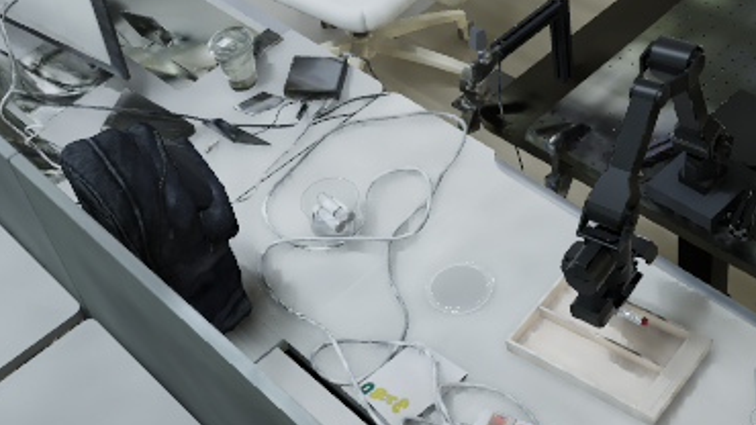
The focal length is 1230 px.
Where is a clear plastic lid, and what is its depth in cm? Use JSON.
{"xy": [442, 287], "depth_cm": 221.6}
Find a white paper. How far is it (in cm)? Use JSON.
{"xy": [387, 393], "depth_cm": 206.3}
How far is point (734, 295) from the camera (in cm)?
297.8
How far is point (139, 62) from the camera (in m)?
2.86
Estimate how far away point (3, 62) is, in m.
2.95
